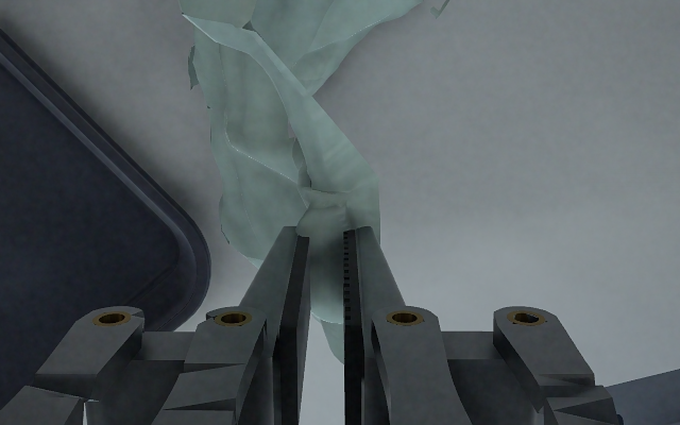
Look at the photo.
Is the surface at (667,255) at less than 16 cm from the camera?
Nope
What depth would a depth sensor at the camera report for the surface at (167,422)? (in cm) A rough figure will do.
Depth: 8 cm.
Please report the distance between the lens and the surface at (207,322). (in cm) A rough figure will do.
It's about 11 cm away.
